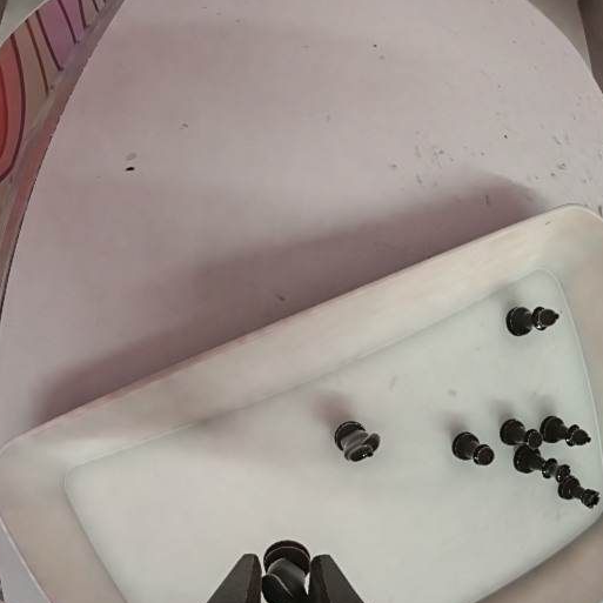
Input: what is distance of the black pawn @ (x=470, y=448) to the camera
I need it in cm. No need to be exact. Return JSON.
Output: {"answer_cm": 13}
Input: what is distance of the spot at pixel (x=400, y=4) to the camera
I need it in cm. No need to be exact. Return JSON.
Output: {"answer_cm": 18}
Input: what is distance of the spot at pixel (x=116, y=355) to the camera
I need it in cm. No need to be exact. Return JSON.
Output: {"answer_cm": 14}
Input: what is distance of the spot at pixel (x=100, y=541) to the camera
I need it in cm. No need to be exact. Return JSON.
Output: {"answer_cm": 13}
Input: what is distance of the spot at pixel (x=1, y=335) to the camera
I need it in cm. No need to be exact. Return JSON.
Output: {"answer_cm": 14}
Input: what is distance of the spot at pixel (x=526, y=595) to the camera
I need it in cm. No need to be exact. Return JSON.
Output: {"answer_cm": 12}
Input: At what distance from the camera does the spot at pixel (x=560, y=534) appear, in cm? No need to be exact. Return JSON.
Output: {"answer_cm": 14}
